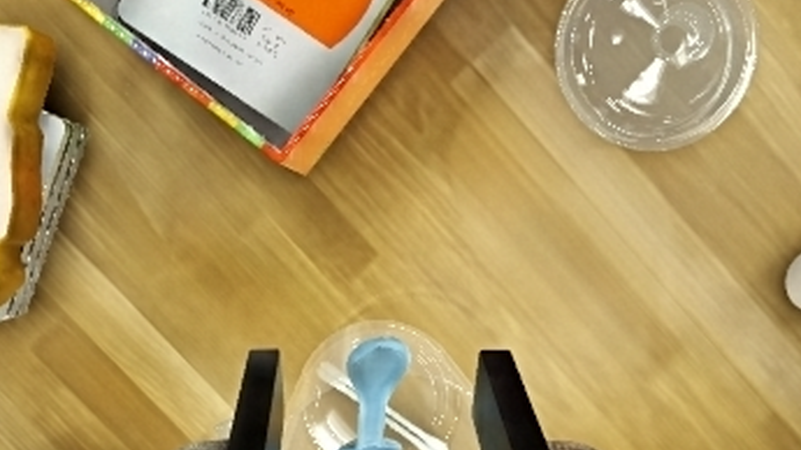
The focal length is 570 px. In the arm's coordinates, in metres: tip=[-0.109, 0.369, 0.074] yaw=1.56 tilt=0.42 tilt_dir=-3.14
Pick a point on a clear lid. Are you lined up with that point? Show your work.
Clear lid: at (676, 80)
Spot straight below the gripper: (375, 350)
Offset right in the picture ≈ 0.138 m
Offset up in the picture ≈ 0.096 m
Picture right, in the arm's axes = (cos(yaw), sin(yaw)) = (cos(1.56), sin(1.56)) = (0.011, 1.000)
Picture up, in the arm's axes = (-sin(yaw), cos(yaw)) = (-1.000, 0.011)
Move = offset right * picture right + offset up * picture up = 0.138 * (0.011, 1.000) + 0.096 * (-1.000, 0.011) = (-0.094, 0.139) m
New position = tip + move = (-0.109, 0.369) + (-0.094, 0.139) = (-0.203, 0.508) m
Length of the move = sqrt((-0.094)^2 + 0.139^2) = 0.168 m
Lined up (within 0.02 m)? 0.168 >= 0.02, so no
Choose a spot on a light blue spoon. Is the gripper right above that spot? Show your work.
Light blue spoon: at (372, 390)
Spot straight below the gripper: (375, 350)
Offset right in the picture ≈ 0.000 m
Offset up in the picture ≈ -0.021 m
Picture right, in the arm's axes = (cos(yaw), sin(yaw)) = (cos(1.56), sin(1.56)) = (0.011, 1.000)
Picture up, in the arm's axes = (-sin(yaw), cos(yaw)) = (-1.000, 0.011)
Move = offset right * picture right + offset up * picture up = 0.000 * (0.011, 1.000) + (-0.021) * (-1.000, 0.011) = (0.021, 0.000) m
New position = tip + move = (-0.109, 0.369) + (0.021, 0.000) = (-0.088, 0.369) m
Length of the move = sqrt(0.021^2 + 0.000^2) = 0.021 m
Lined up (within 0.02 m)? 0.021 >= 0.02, so no
